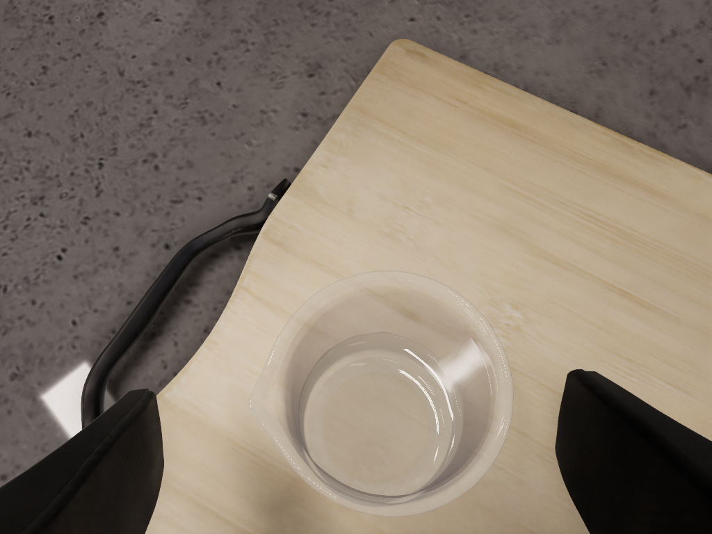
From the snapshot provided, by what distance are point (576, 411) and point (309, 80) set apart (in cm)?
17.8

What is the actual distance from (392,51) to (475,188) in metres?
0.065

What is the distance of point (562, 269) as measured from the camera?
0.635ft

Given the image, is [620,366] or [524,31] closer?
[620,366]

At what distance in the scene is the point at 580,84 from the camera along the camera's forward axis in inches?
9.66

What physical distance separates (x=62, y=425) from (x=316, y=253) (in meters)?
0.099

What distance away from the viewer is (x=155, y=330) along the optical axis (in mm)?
205

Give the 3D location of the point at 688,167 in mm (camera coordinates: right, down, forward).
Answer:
(117, -35, 209)

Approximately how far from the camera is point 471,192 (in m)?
0.204

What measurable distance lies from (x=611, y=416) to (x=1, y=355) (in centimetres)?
19.1

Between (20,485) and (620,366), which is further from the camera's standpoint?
(620,366)

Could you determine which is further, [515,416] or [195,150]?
[195,150]

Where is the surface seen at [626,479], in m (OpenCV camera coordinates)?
(0.045, 0.035, 0.098)

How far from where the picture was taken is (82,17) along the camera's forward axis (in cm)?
25.8

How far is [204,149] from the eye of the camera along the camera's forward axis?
0.763ft

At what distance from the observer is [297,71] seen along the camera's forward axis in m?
0.247

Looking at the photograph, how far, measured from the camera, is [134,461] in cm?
10.7
